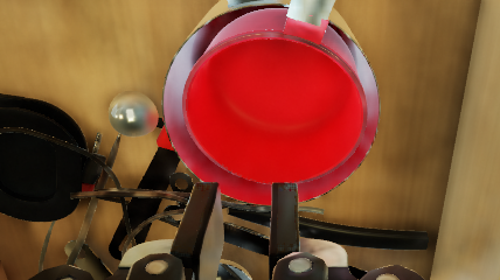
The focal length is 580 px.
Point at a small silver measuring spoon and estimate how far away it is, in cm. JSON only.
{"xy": [144, 116], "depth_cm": 26.6}
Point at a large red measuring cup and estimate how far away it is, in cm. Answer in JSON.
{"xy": [307, 91], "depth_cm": 25.8}
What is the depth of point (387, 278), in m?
0.12
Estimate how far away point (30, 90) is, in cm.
26.9
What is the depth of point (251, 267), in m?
0.33
